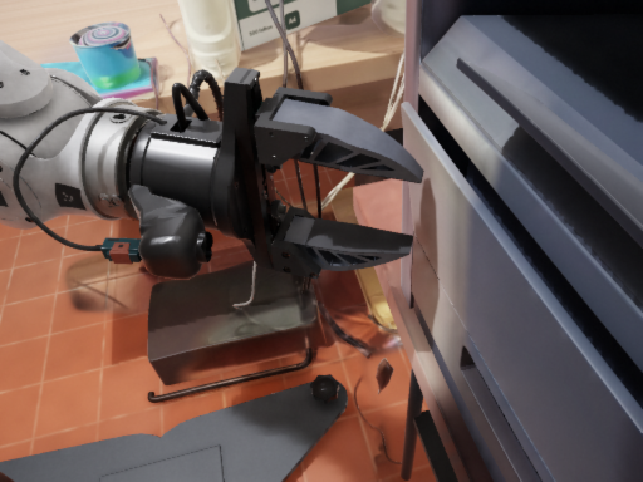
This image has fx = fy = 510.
**Question:** dist the blue cup at (123, 64) to the spot at pixel (271, 198)?
**Answer:** Measured point to point, the blue cup at (123, 64) and the spot at pixel (271, 198) are 0.522 m apart.

**Question:** dist the bent dark tube at (291, 368) to the whitish cord at (388, 113)?
**Answer:** Measured point to point, the bent dark tube at (291, 368) and the whitish cord at (388, 113) are 0.704 m apart.

**Question:** dist the spot at pixel (166, 157) to the spot at pixel (236, 354)?
**Answer:** Measured point to point, the spot at pixel (166, 157) and the spot at pixel (236, 354) are 1.007 m apart.

**Question:** dist the spot at pixel (490, 113) to the spot at pixel (180, 365)?
**Answer:** Measured point to point, the spot at pixel (490, 113) and the spot at pixel (180, 365) are 1.131 m apart.

**Question:** dist the spot at pixel (481, 289) to the spot at pixel (240, 451)?
**Answer:** Measured point to point, the spot at pixel (481, 289) and the spot at pixel (240, 451) are 0.981 m apart.

**Question:** Which sits in front relative to the camera, the bent dark tube at (291, 368) or the blue cup at (123, 64)?
**Answer:** Depth-wise, of the bent dark tube at (291, 368) and the blue cup at (123, 64), the nearer is the blue cup.

